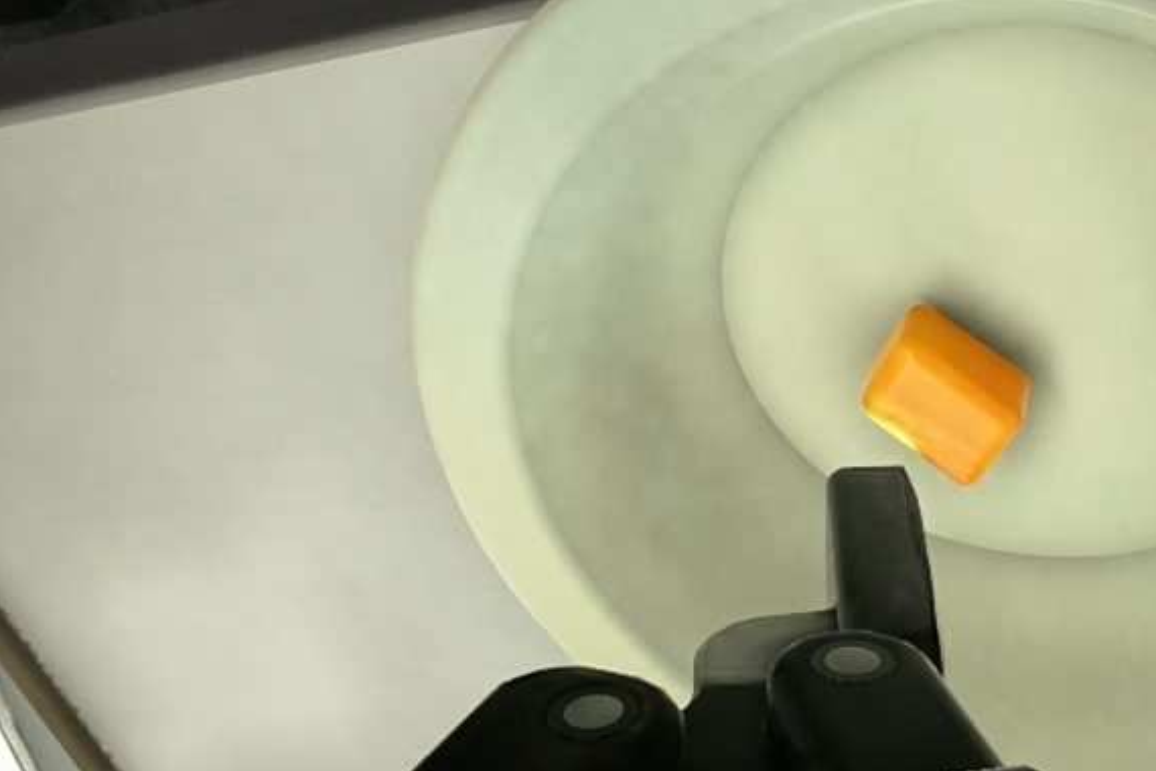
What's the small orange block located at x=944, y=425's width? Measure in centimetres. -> 2.2
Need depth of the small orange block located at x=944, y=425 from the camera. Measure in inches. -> 9.8
